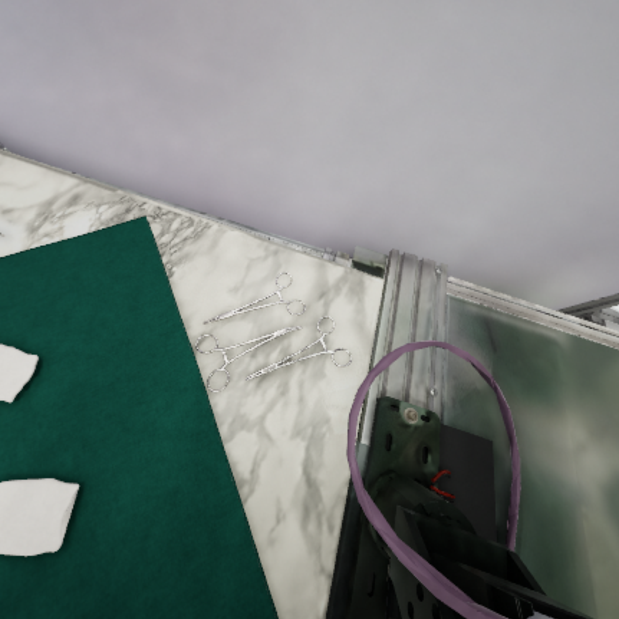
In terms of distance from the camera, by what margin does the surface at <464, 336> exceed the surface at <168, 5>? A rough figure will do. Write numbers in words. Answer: Seventeen centimetres
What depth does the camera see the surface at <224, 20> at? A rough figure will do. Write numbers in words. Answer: Sixteen centimetres
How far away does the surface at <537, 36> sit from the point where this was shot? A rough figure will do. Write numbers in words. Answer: Fifteen centimetres
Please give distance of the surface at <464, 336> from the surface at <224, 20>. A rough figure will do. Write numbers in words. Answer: Forty-two centimetres
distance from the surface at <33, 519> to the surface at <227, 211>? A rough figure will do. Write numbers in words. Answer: Forty-one centimetres
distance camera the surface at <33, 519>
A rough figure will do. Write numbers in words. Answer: Nineteen centimetres
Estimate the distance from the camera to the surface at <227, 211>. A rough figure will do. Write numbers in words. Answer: Thirty-seven centimetres
